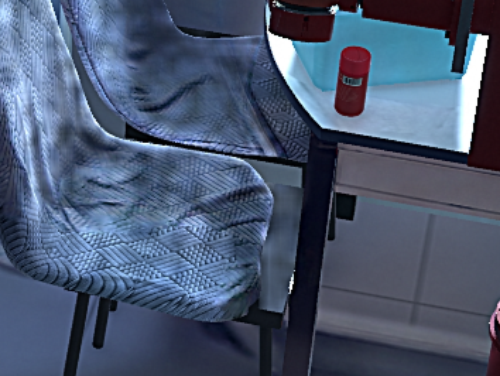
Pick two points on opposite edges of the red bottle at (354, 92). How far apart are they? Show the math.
Real size ≈ 4.6 cm
Opposite edges: (336, 90), (365, 94)
Size in pixels = √((365 − 336)² + (94 − 90)²) = 29 px
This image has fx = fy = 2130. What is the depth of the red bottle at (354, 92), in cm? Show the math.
Distance from the camera = focal length × real size ÷ size in pixels = 2130 × 4.6 ÷ 29 = 337.9 cm
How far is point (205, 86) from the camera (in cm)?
389.8
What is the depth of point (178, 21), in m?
4.262
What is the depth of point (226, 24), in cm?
424.0
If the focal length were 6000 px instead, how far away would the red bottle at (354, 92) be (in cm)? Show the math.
Distance from the camera = focal length × real size ÷ size in pixels = 6000 × 4.6 ÷ 29 = 951.7 cm
